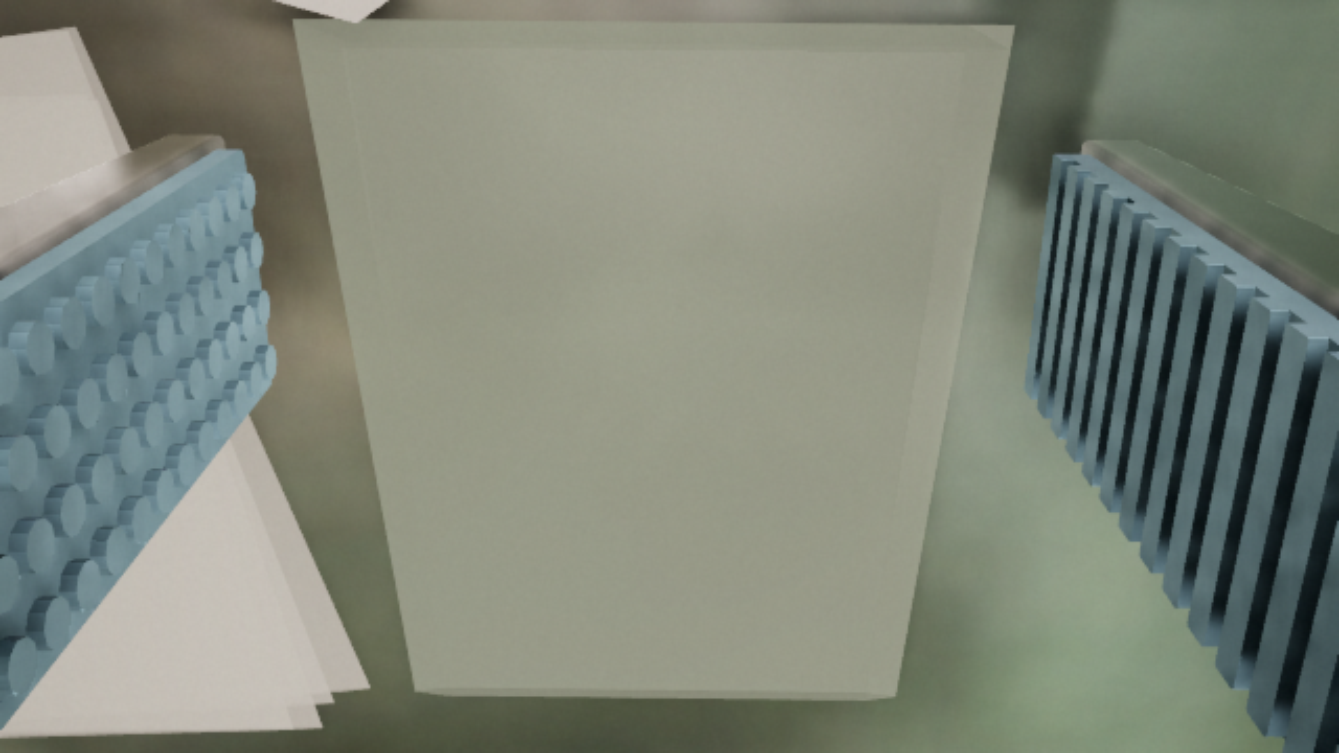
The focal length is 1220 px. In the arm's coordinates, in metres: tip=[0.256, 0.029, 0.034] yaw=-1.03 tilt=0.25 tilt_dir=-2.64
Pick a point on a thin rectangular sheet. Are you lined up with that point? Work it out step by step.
Thin rectangular sheet: pixel (647, 260)
Going straight down, the gripper lands at: (655, 226)
Error right in the picture ~ -0.001 m
Error up in the picture ~ -0.003 m
Picture right, in the arm's axes = (cos(yaw), sin(yaw)) = (cos(-1.03), sin(-1.03)) = (0.515, -0.857)
Picture up, in the arm's axes = (-sin(yaw), cos(yaw)) = (0.857, 0.515)
Move = error right * picture right + error up * picture up = -0.001 * (0.515, -0.857) + (-0.003) * (0.857, 0.515) = (-0.003, -0.001) m
Goal = tip + move = (0.256, 0.029) + (-0.003, -0.001) = (0.253, 0.028) m
Distance to move = sqrt((-0.003)**2 + (-0.001)**2) = 0.003 m
Lined up (within 0.02 m)? 0.003 < 0.02, so yes
